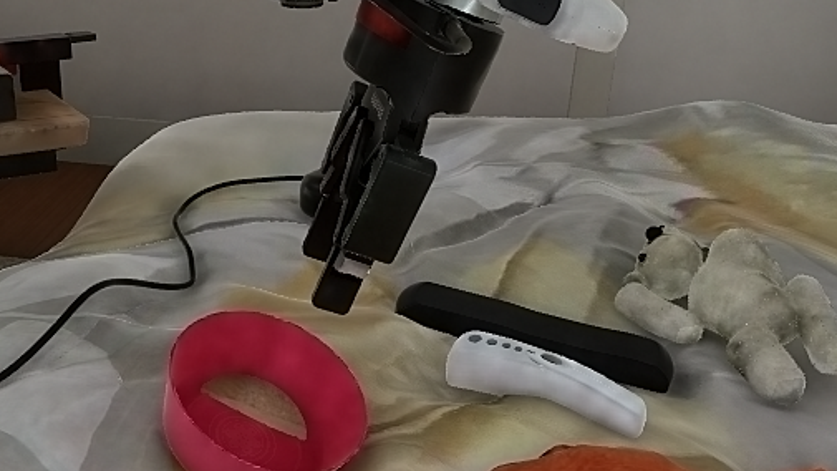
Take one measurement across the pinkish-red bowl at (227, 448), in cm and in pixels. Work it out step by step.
Real size ≈ 11.8 cm
Opposite edges: (165, 397), (367, 421)
Size in pixels = √((367 - 165)² + (421 - 397)²) = 203 px
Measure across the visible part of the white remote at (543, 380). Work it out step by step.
Real size ≈ 13.1 cm
Opposite edges: (449, 353), (646, 410)
Size in pixels = √((646 - 449)² + (410 - 353)²) = 205 px
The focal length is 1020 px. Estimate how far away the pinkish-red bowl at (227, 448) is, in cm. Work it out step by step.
Depth = focal length × real size / size in pixels = 1020 × 11.8 / 203 = 59.3 cm
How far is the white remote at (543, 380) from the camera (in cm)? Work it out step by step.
Depth = focal length × real size / size in pixels = 1020 × 13.1 / 205 = 65.2 cm
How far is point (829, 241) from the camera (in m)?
1.032
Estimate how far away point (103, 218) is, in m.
0.940
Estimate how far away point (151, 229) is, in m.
0.904
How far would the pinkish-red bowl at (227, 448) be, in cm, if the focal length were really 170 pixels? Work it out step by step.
Depth = focal length × real size / size in pixels = 170 × 11.8 / 203 = 9.9 cm
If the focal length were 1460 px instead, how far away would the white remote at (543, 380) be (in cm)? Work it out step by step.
Depth = focal length × real size / size in pixels = 1460 × 13.1 / 205 = 93.3 cm
